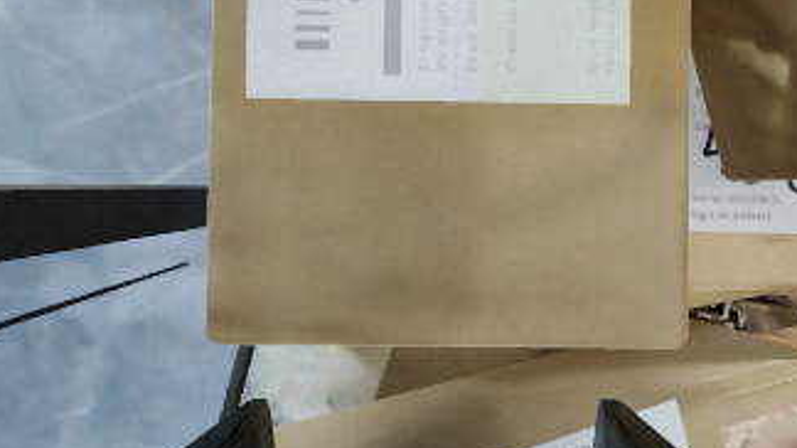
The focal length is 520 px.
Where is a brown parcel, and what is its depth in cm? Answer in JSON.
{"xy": [367, 119], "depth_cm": 10.1}
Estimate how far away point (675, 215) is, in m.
0.10
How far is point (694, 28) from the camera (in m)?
0.19
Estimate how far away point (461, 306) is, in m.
0.10
